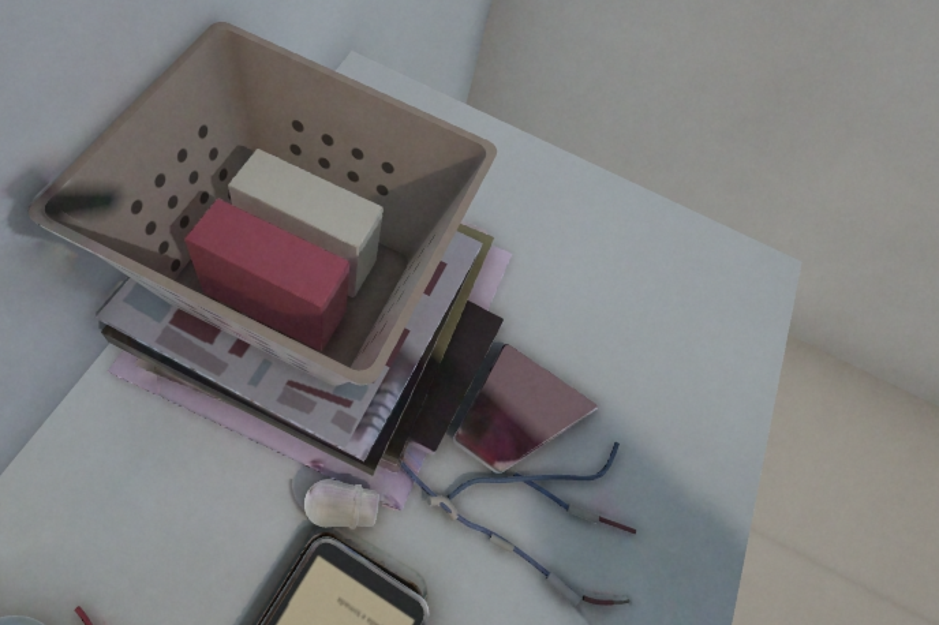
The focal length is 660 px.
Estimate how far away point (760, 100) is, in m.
1.06
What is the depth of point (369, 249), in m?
0.42
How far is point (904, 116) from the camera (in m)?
0.97
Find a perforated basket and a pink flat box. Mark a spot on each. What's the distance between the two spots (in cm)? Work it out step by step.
Perforated basket: pixel (422, 190), depth ≈ 42.7 cm
Pink flat box: pixel (509, 399), depth ≈ 47.2 cm
Difference across the image ≈ 15.8 cm
Depth difference = 47.2 - 42.7 = 4.5 cm
Straight-line distance = sqrt(difference across the image^2 + depth difference^2) = sqrt(15.8^2 + 4.5^2) = 16.4 cm
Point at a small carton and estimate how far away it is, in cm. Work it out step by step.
Position in the image: (276, 287)
Edge pixels: (189, 233), (345, 311)
Size in pixels = sqrt((345 - 189)^2 + (311 - 233)^2) = 174 px
Real size ≈ 10.6 cm
Distance = focal length * real size / size in pixels = 660 * 10.6 / 174 = 40.2 cm
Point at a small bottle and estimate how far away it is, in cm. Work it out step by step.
Position in the image: (347, 508)
Edge pixels: (315, 501), (377, 512)
Size in pixels = sqrt((377 - 315)^2 + (512 - 501)^2) = 63 px
Real size ≈ 4.0 cm
Distance = focal length * real size / size in pixels = 660 * 4.0 / 63 = 41.9 cm
